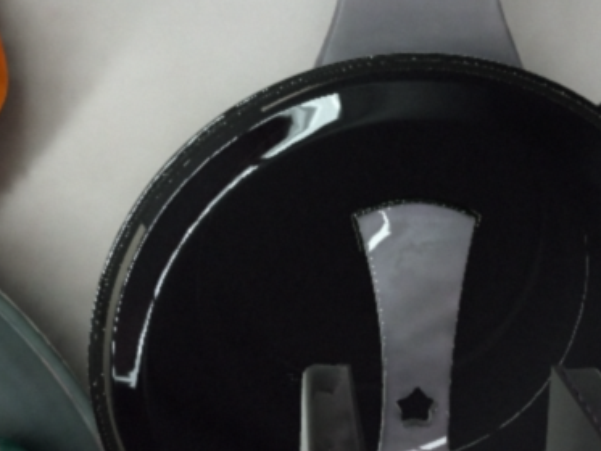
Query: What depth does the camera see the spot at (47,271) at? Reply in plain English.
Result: The estimated depth of the spot at (47,271) from the camera is 28.2cm.
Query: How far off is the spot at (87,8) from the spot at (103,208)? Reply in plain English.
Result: A string stretched from the spot at (103,208) to the spot at (87,8) would measure 5.0cm.
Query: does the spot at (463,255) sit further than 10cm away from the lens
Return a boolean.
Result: true
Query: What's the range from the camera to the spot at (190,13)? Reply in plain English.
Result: Relative to the camera, the spot at (190,13) sits at a depth of 26.9cm.
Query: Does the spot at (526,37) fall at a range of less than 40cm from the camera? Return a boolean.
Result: true
